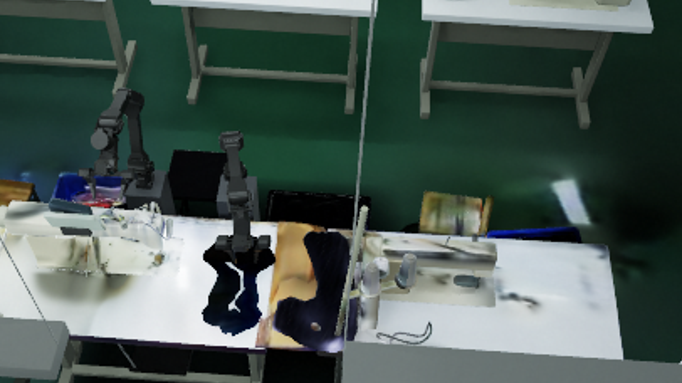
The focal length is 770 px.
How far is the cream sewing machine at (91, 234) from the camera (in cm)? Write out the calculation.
Real size: about 61.5 cm
Edge pixels: (6, 229), (184, 241)
Size in pixels = sqrt((184 - 6)^2 + (241 - 229)^2) = 178 px
Distance from the camera = focal length * real size / size in pixels = 770 * 61.5 / 178 = 266.0 cm
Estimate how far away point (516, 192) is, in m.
4.021
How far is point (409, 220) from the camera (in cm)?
390.5
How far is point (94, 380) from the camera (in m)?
3.385
